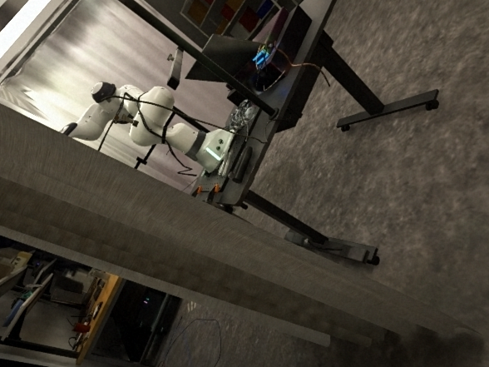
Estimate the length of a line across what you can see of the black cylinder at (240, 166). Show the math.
Physical span ≈ 15.3 cm
Opposite edges: (233, 181), (251, 146)
Apparent span = √((251 - 233)² + (181 - 146)²) = 39 px
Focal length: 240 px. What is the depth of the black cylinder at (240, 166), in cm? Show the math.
Distance = focal length × physical span / apparent span = 240 × 15.3 / 39 = 94.2 cm
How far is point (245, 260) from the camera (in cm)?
59.0
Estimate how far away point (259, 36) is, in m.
1.16
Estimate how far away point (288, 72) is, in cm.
100.3
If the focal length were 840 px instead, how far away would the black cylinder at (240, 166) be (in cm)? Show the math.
Distance = focal length × physical span / apparent span = 840 × 15.3 / 39 = 329.5 cm
